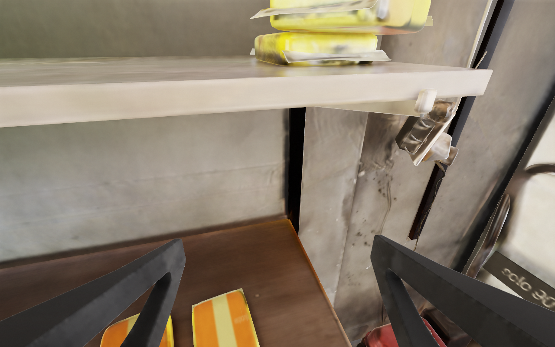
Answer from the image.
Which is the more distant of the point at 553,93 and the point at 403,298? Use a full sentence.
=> Of the point at 553,93 and the point at 403,298, the one sitting further away is the point at 553,93.
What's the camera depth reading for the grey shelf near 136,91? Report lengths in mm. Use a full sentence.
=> In camera coordinates, the grey shelf near 136,91 has a depth of 97 mm.
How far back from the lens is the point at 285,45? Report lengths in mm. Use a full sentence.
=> From where the picture was taken, the point at 285,45 is about 164 mm away.
